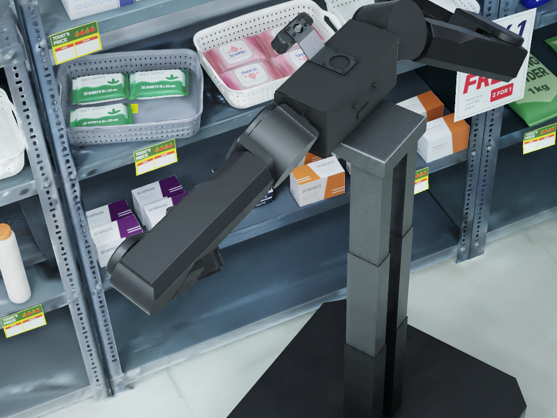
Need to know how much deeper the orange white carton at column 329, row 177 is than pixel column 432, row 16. 1.3 ft
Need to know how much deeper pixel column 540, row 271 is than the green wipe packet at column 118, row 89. 2.4 ft
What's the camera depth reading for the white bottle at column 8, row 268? 9.3 ft
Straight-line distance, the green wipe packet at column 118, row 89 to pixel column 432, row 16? 2.5 ft
